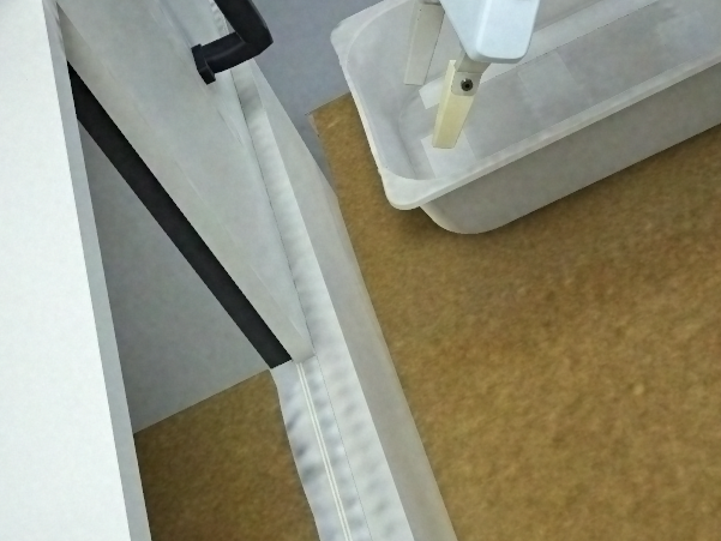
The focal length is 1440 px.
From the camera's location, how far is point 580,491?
1162mm

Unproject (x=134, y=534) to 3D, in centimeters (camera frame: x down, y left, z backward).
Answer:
(9.1, 7.8, -49.9)

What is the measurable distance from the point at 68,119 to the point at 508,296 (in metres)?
0.697

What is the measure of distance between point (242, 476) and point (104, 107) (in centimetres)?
28.8

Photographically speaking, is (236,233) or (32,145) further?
(236,233)

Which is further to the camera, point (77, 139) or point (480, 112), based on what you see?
point (480, 112)

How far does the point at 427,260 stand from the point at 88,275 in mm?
807

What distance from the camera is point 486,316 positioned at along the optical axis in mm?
1308

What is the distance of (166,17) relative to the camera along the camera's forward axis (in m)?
1.099

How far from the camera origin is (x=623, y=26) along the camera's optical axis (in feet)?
4.791

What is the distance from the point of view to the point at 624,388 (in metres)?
1.204

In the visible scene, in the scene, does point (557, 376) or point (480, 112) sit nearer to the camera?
point (557, 376)

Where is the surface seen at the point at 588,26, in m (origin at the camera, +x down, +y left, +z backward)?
(-0.252, -0.236, -1.480)

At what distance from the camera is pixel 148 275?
957 mm

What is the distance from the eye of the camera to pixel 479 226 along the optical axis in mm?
1357

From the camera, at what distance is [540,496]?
1.174m

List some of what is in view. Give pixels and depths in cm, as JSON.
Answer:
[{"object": "sliding cabinet door", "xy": [173, 116], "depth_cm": 94.7}]

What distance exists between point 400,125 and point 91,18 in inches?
26.74
